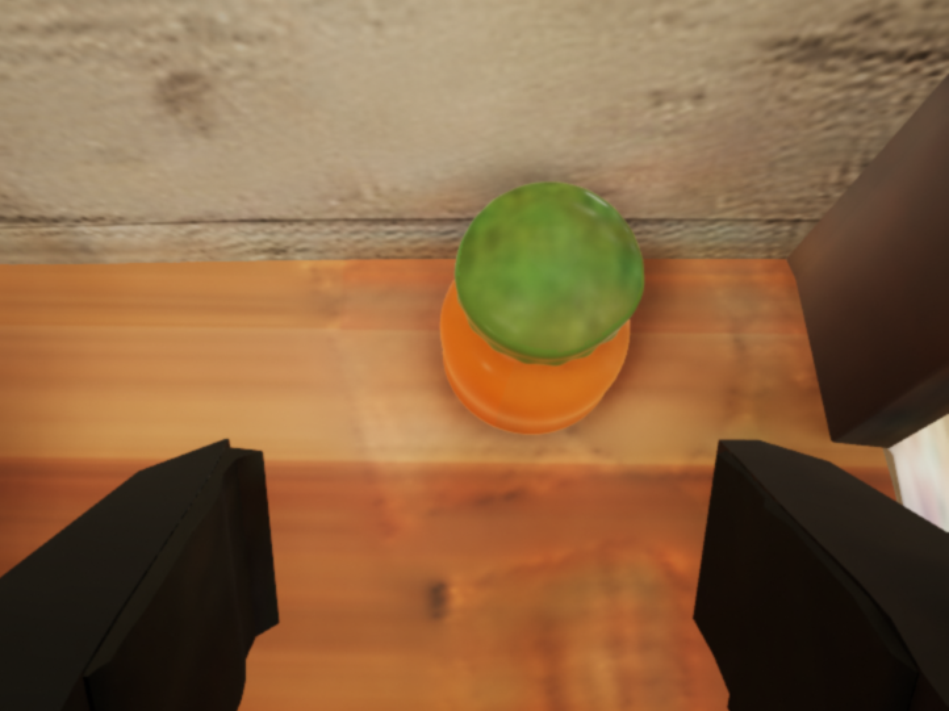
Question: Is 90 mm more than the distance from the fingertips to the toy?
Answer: yes

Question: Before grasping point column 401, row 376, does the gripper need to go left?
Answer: yes

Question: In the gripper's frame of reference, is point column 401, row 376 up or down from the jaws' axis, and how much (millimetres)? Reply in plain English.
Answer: It's 16 mm down in the gripper's frame.

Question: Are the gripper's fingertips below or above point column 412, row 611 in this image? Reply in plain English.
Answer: In the image, the gripper's fingertips are above point column 412, row 611.

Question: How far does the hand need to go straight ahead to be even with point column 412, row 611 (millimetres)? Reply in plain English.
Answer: 43 mm along the approach axis.

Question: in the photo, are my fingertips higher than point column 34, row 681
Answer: Yes.

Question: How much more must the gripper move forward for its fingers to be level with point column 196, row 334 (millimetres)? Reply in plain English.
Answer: 82 mm along the approach axis.

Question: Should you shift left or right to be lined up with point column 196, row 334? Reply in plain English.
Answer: The answer is left.

